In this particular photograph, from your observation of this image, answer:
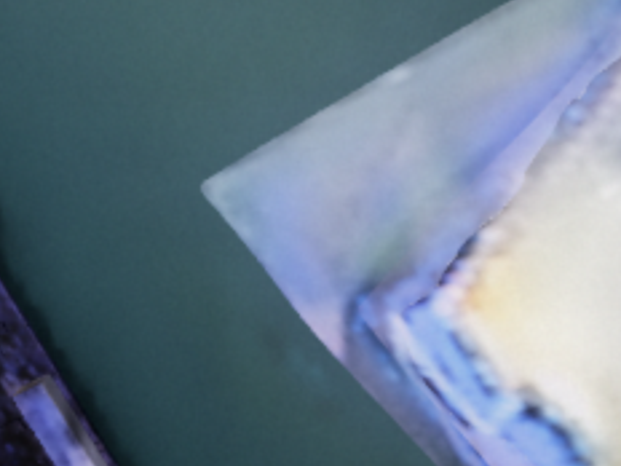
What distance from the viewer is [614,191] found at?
0.502 feet

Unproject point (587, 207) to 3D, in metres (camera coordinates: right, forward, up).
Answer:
(0.032, 0.154, 0.003)

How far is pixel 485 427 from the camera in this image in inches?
6.55

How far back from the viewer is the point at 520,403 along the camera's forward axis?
6.43 inches

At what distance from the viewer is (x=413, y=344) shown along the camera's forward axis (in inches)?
6.47

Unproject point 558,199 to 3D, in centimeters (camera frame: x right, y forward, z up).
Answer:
(2.9, 15.5, 0.4)

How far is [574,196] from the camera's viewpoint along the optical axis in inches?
6.08

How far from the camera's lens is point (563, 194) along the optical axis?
0.508ft

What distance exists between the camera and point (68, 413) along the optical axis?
0.559ft

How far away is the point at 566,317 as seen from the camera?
0.16 meters

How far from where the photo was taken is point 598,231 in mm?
155
